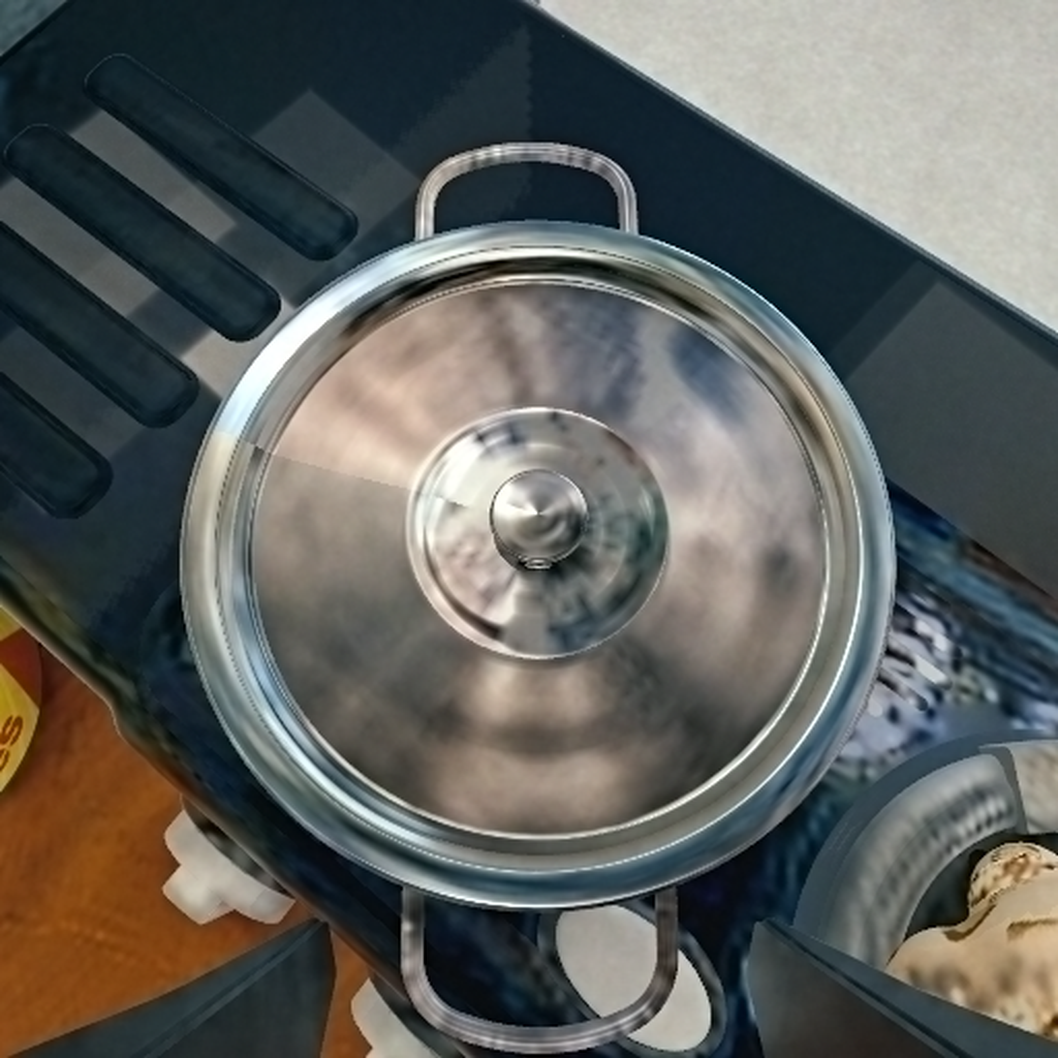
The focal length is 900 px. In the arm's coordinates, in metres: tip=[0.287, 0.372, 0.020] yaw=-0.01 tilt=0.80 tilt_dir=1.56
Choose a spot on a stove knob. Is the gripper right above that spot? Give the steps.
Stove knob: pixel (215, 885)
Going straight down, the gripper lands at: (540, 914)
Gap right in the image ≈ -0.058 m
Gap up in the image ≈ 0.003 m
Image right, in the arm's axes = (cos(yaw), sin(yaw)) = (cos(-0.01), sin(-0.01)) = (1.000, -0.010)
Image up, in the arm's axes = (-sin(yaw), cos(yaw)) = (0.010, 1.000)
Move = gap right × image right + gap up × image up = -0.058 × (1.000, -0.010) + 0.003 × (0.010, 1.000) = (-0.058, 0.004) m
Target = tip + move = (0.287, 0.372) + (-0.058, 0.004) = (0.229, 0.376) m
Length of the move = √((-0.058)² + 0.004²) = 0.058 m
Lined up (within 0.02 m)? 0.058 ≥ 0.02, so no
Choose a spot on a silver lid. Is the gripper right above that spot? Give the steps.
Silver lid: pixel (608, 600)
Going straight down, the gripper lands at: (540, 914)
Gap right in the image ≈ 0.009 m
Gap up in the image ≈ 0.044 m
Image right, in the arm's axes = (cos(yaw), sin(yaw)) = (cos(-0.01), sin(-0.01)) = (1.000, -0.010)
Image up, in the arm's axes = (-sin(yaw), cos(yaw)) = (0.010, 1.000)
Move = gap right × image right + gap up × image up = 0.009 × (1.000, -0.010) + 0.044 × (0.010, 1.000) = (0.009, 0.044) m
Target = tip + move = (0.287, 0.372) + (0.009, 0.044) = (0.296, 0.416) m
Length of the move = √(0.009² + 0.044²) = 0.045 m
Lined up (within 0.02 m)? 0.045 ≥ 0.02, so no
